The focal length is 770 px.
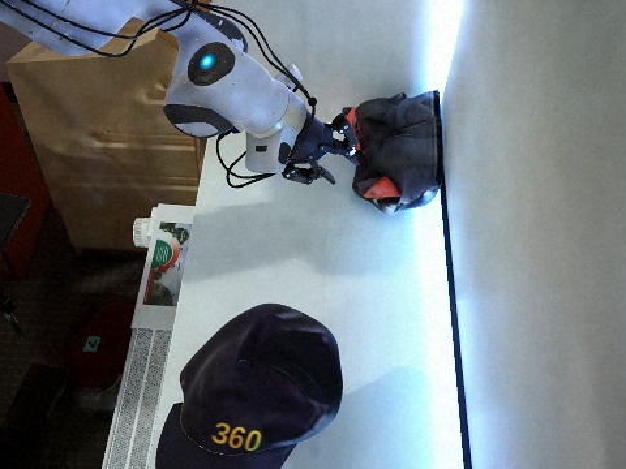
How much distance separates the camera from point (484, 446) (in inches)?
37.07

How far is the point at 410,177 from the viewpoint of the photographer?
4.349 feet

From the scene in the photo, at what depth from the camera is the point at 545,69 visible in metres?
0.71

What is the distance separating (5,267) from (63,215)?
216 mm

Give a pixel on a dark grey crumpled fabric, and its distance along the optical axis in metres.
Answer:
(389, 142), 1.366 metres

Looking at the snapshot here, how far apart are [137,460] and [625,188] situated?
95.3 cm

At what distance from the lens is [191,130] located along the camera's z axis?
3.716ft

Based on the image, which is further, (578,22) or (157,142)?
(157,142)

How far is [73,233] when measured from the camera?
216.7 cm

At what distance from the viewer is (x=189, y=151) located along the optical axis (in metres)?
1.89

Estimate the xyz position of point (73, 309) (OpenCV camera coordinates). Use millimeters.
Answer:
(-671, 210, 2131)

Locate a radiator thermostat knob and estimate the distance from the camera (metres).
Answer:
(142, 228), 1.553 metres

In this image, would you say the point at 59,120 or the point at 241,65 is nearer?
the point at 241,65

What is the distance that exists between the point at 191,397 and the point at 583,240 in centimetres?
51.5

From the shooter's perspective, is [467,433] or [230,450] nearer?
[230,450]

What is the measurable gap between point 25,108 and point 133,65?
0.32m

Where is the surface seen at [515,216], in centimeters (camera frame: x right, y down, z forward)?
(20.9, -1.8, 80.0)

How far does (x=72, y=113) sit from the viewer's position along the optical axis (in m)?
1.81

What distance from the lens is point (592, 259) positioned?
559 millimetres
